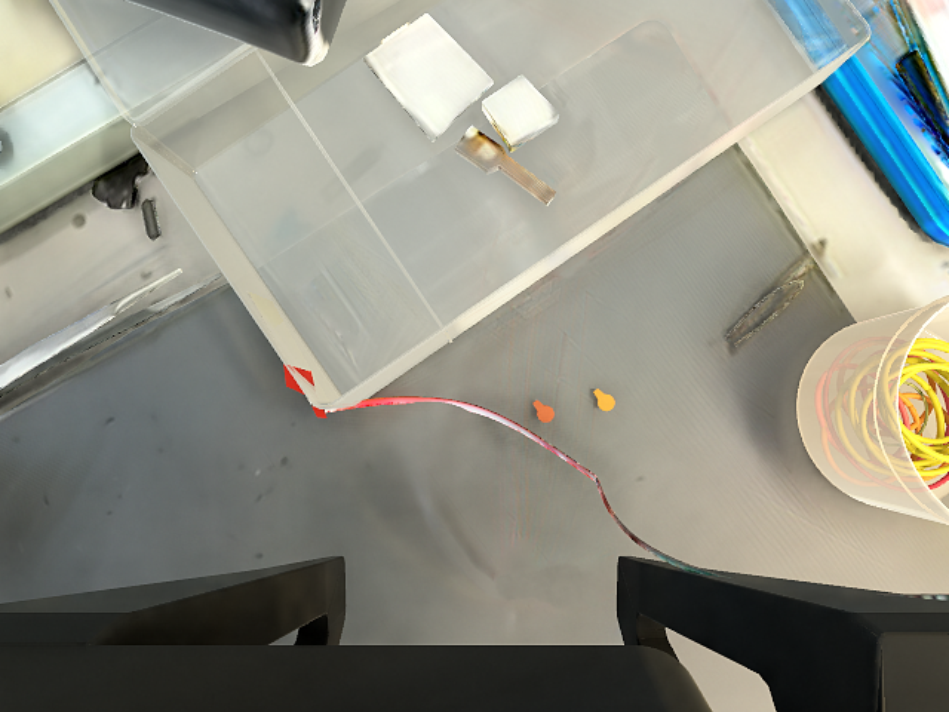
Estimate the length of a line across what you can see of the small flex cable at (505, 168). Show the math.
Actual span ≈ 3.7 cm
Endpoints: (462, 138), (551, 200)
Apparent span = √((551 - 462)² + (200 - 138)²) = 108 px
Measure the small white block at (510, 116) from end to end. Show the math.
Actual span ≈ 1.9 cm
Endpoints: (493, 128), (542, 96)
Apparent span = √((542 - 493)² + (128 - 96)²) = 59 px
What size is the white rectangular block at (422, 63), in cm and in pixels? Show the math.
Actual span ≈ 3.7 cm
Endpoints: (397, 34), (463, 112)
Apparent span = √((463 - 397)² + (112 - 34)²) = 102 px
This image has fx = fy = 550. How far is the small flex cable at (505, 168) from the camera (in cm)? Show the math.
Distance = focal length × actual span / apparent span = 550 × 3.7 / 108 = 18.8 cm
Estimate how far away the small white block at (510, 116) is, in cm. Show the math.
Distance = focal length × actual span / apparent span = 550 × 1.9 / 59 = 17.7 cm
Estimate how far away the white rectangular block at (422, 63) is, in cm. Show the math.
Distance = focal length × actual span / apparent span = 550 × 3.7 / 102 = 20.0 cm
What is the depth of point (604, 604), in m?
0.182
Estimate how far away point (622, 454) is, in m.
0.186
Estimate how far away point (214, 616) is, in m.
0.066
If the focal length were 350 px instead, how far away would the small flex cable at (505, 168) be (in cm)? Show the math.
Distance = focal length × actual span / apparent span = 350 × 3.7 / 108 = 12.0 cm
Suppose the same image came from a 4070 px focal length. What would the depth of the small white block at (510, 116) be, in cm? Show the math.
Distance = focal length × actual span / apparent span = 4070 × 1.9 / 59 = 131.1 cm
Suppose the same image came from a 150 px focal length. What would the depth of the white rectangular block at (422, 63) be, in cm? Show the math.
Distance = focal length × actual span / apparent span = 150 × 3.7 / 102 = 5.4 cm
